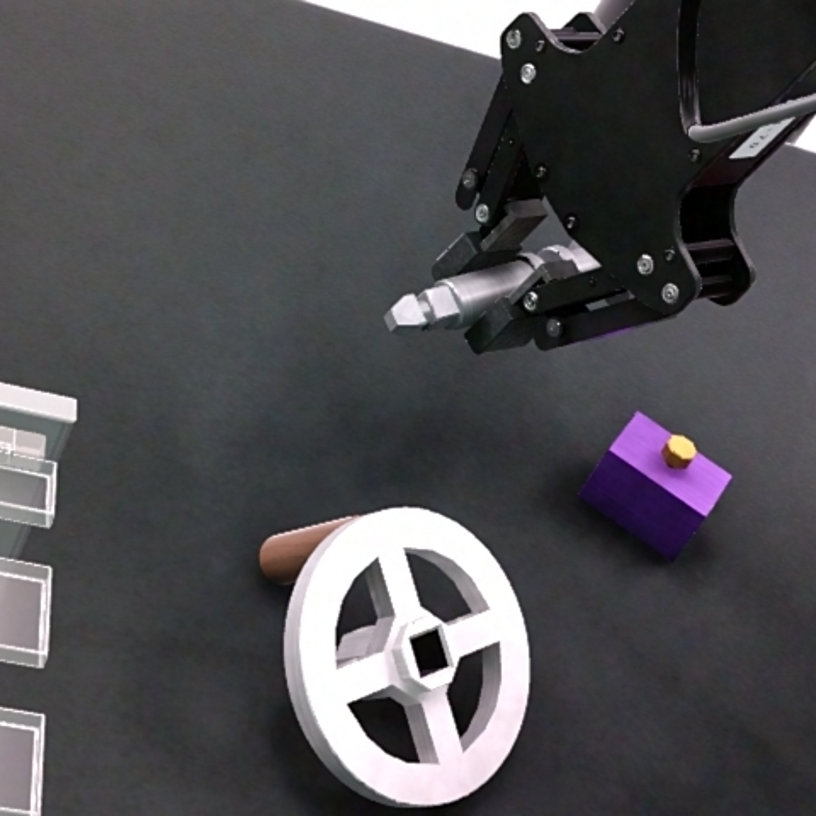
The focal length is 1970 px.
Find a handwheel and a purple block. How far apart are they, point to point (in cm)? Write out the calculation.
Handwheel: at (386, 663), depth ~ 46.8 cm
Purple block: at (667, 485), depth ~ 56.5 cm
Difference across the image ~ 9.0 cm
Depth difference = 56.5 - 46.8 = 9.7 cm
Straight-line distance = sqrt(difference across the image**2 + depth difference**2) = sqrt(9.0**2 + 9.7**2) = 13.2 cm
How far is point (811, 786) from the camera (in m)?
0.533
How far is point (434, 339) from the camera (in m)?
0.606
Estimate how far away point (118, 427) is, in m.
0.526
